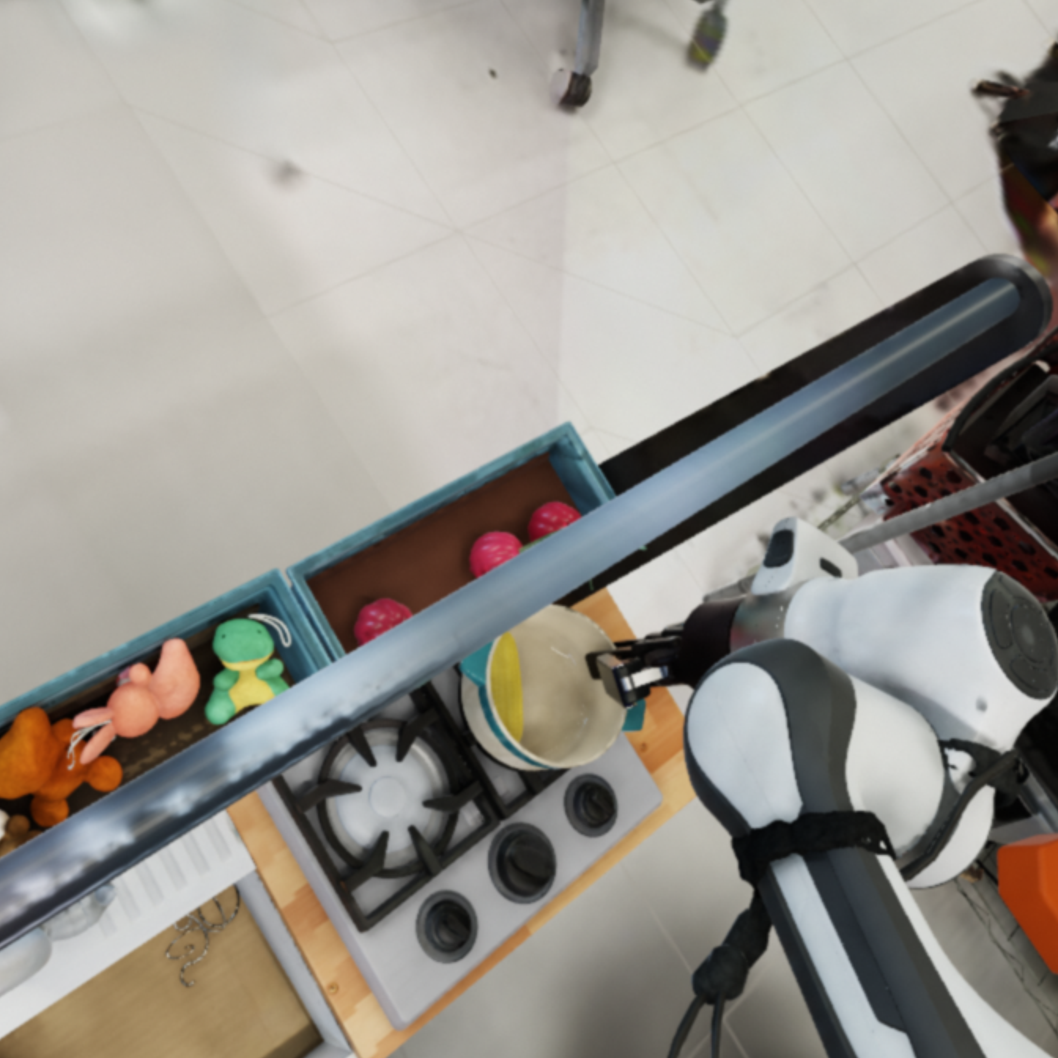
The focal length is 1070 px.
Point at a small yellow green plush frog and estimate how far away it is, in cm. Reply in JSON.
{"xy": [260, 687], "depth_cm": 67.1}
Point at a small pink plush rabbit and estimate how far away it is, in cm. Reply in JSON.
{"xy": [134, 693], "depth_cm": 62.9}
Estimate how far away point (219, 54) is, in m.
1.744
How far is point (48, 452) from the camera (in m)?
1.411
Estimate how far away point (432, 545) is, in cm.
77.5
